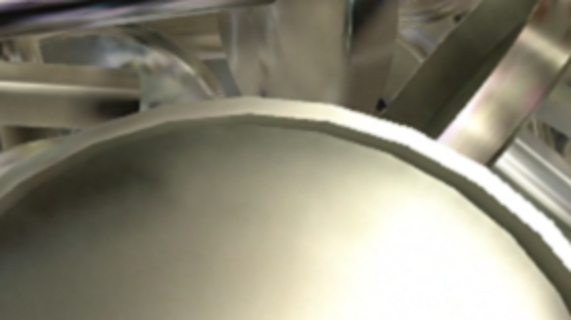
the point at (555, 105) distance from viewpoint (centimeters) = 36.9
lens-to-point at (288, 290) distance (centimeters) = 10.4
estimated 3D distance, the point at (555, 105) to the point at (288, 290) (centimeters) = 27.7
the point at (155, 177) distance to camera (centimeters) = 10.3
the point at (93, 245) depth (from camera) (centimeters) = 10.3
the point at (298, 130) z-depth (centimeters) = 10.4
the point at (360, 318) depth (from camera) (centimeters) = 10.4
